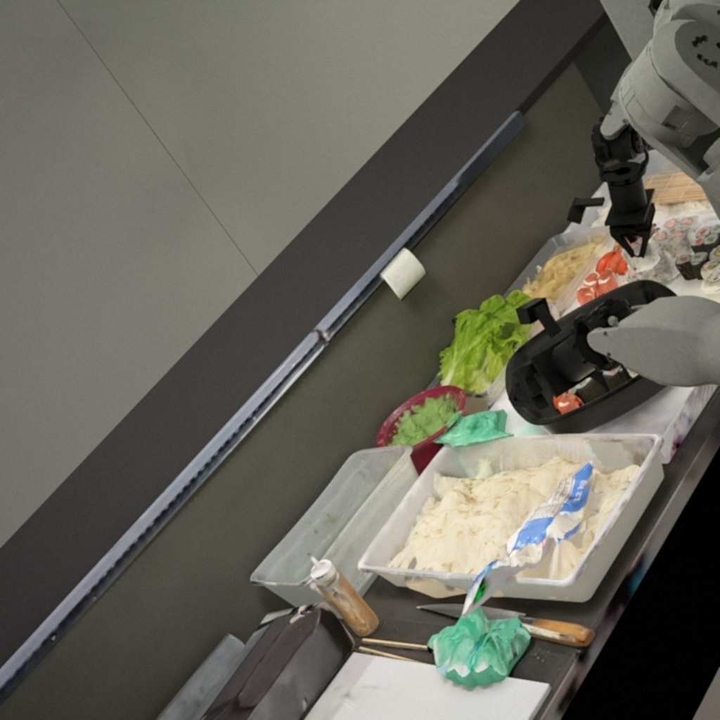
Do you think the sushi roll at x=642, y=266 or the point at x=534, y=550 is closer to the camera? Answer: point at x=534, y=550
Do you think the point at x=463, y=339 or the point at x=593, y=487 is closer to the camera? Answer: point at x=593, y=487
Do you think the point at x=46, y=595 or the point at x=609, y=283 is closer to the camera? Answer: point at x=46, y=595
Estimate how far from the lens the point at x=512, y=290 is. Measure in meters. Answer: 2.51
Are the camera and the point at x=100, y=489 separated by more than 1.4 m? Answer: yes
